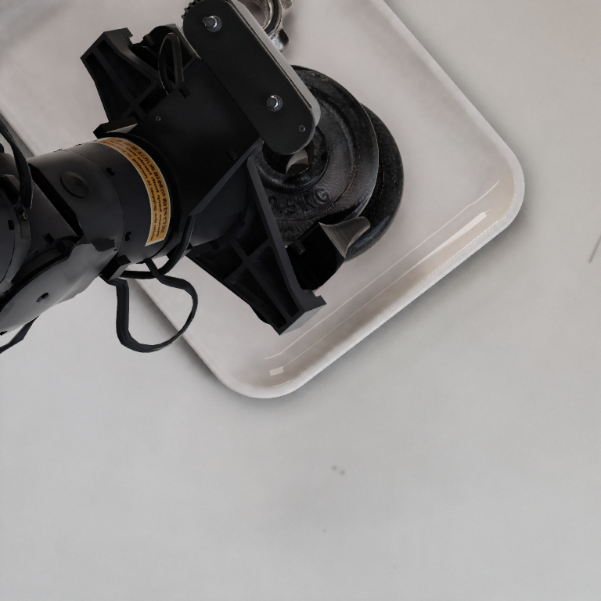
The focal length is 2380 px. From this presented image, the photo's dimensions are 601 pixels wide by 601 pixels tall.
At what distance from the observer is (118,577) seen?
117.1 cm

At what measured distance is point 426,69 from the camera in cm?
124.1

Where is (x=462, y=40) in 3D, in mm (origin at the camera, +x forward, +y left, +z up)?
(1260, -86, 138)

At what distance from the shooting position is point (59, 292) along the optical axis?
991 mm

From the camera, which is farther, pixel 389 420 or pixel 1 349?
pixel 389 420

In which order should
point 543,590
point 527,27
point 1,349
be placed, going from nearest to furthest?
point 1,349 < point 543,590 < point 527,27

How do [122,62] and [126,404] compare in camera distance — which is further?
[126,404]

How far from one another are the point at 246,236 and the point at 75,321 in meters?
0.14

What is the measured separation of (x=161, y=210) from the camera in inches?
40.88

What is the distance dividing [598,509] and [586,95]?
8.73 inches

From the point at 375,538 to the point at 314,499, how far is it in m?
0.04

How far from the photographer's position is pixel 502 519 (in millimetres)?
1189

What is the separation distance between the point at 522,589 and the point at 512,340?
0.421 ft

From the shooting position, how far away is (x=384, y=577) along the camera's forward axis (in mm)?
1178

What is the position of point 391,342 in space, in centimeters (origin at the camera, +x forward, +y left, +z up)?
(121.2, -4.6, -2.1)

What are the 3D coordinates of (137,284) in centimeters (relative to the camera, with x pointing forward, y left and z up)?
(121.4, 8.3, 0.8)

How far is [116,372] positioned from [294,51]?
7.72 inches

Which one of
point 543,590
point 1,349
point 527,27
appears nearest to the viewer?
point 1,349

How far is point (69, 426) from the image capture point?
1.19m

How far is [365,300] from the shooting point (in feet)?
3.97

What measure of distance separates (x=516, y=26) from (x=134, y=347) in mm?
327

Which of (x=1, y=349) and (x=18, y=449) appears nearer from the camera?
(x=1, y=349)

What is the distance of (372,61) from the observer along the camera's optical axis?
1.25 m
